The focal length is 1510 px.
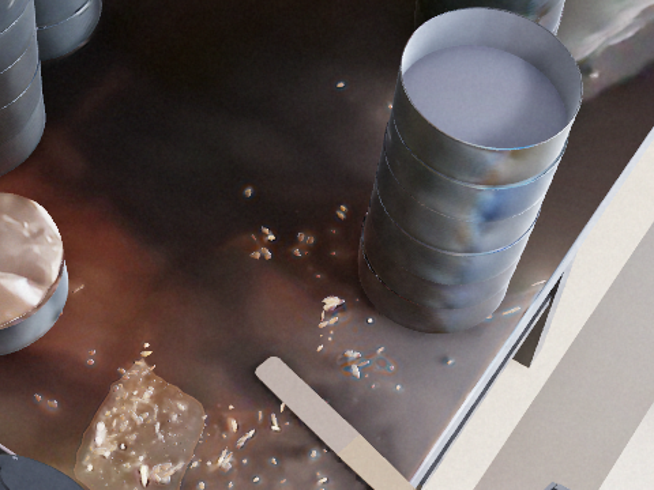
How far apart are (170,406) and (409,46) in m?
0.406

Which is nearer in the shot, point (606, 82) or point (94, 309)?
point (94, 309)

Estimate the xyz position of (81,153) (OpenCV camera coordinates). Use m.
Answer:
(-0.254, -0.095, 1.550)

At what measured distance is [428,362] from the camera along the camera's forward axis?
1.441m

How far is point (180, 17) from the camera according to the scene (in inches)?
65.17

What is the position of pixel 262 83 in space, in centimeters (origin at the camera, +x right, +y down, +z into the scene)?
(-6.9, -17.3, 161.2)

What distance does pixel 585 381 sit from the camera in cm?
228.9

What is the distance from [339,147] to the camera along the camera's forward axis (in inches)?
61.88

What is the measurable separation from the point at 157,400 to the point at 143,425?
0.091 feet

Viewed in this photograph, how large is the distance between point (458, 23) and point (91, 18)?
19.22 inches

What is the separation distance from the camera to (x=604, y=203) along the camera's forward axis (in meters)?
1.556

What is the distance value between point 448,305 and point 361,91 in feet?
1.030

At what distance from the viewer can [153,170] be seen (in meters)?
1.543

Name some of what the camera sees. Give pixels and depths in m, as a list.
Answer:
- flat beige stick [331,425]: 1.390 m

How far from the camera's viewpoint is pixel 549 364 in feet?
7.553

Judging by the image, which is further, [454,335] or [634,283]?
[634,283]

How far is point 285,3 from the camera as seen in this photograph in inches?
65.91
